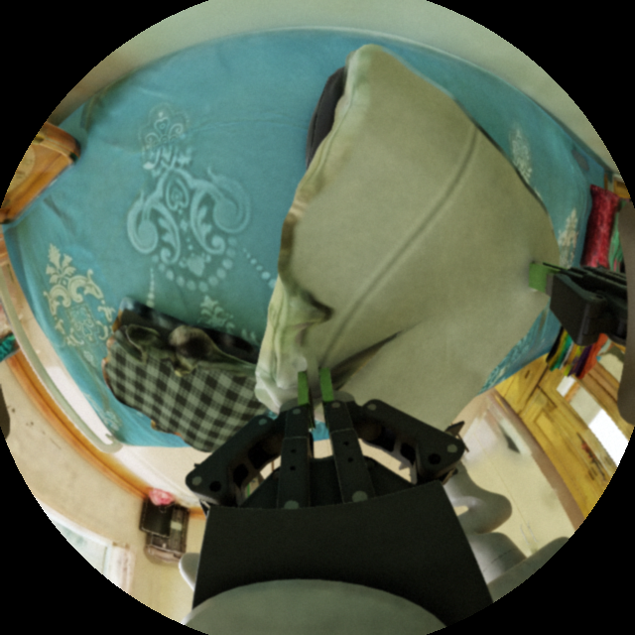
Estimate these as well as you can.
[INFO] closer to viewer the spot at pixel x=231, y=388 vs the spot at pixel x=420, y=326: the spot at pixel x=420, y=326
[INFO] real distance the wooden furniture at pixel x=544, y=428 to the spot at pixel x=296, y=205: 173.2 centimetres
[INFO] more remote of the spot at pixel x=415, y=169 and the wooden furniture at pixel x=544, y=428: the wooden furniture at pixel x=544, y=428
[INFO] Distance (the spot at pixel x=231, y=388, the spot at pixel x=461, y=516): 70.6 centimetres
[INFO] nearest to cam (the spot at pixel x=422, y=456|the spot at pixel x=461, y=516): the spot at pixel x=422, y=456
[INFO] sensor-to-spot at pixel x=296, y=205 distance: 14.3 centimetres
